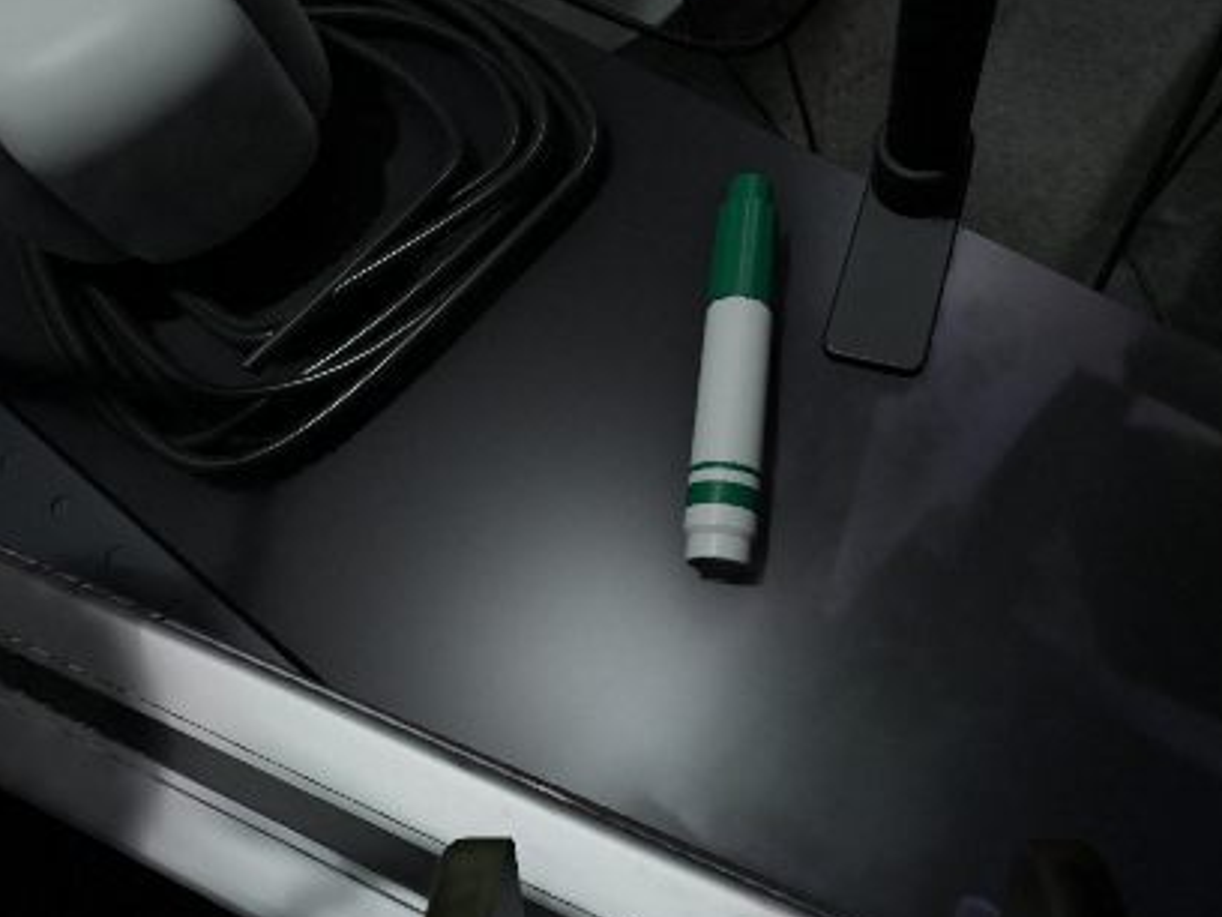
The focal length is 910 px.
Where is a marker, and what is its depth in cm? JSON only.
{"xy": [726, 418], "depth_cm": 23.1}
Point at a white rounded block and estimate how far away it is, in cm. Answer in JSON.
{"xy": [130, 4], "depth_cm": 22.4}
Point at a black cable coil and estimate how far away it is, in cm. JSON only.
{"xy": [429, 16], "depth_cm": 32.1}
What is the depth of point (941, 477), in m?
0.237
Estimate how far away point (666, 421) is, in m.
0.253
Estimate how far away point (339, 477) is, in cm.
25.8
